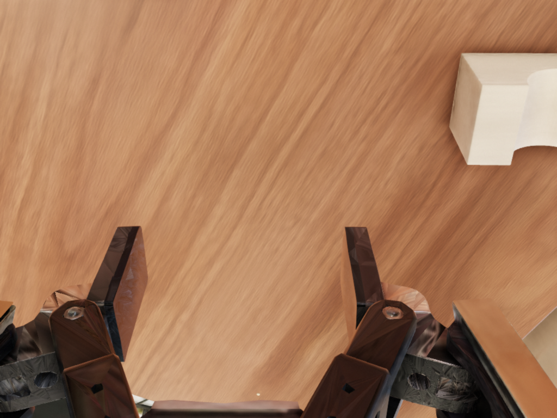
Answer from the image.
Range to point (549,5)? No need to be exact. Approximately 21cm
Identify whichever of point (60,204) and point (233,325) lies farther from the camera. Point (233,325)
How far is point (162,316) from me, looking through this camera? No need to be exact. Approximately 29cm
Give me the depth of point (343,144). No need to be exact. Approximately 24cm
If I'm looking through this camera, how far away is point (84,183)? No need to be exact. Approximately 25cm
